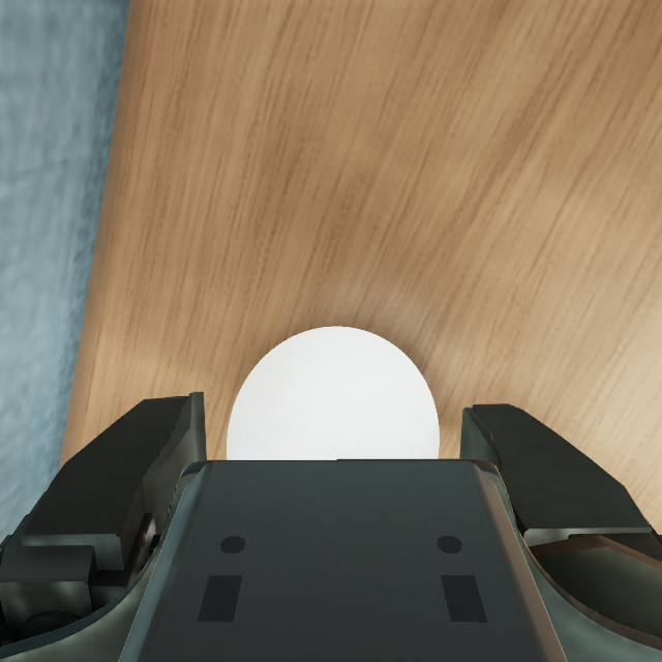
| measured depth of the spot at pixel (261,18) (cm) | 12 |
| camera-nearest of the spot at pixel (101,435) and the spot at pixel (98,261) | spot at pixel (101,435) |
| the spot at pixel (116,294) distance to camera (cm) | 15 |
